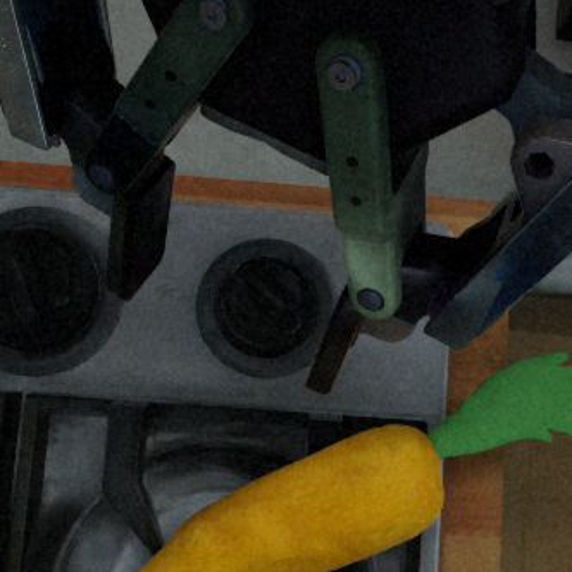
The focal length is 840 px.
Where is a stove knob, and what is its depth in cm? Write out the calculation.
Position in the image: (276, 310)
Endpoints: (213, 306), (320, 306)
Span in pixels = 320 − 213 = 107 px
Actual span ≈ 3.7 cm
Distance from the camera = focal length × actual span / span in pixels = 840 × 3.7 / 107 = 29.0 cm
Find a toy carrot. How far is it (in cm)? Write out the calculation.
Position in the image: (262, 547)
Endpoints: (336, 442), (384, 549)
Span in pixels = √((384 − 336)² + (549 − 442)²) = 117 px
Actual span ≈ 3.4 cm
Distance from the camera = focal length × actual span / span in pixels = 840 × 3.4 / 117 = 24.4 cm
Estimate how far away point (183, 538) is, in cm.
24.7
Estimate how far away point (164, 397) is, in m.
0.291
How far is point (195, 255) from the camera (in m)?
0.297
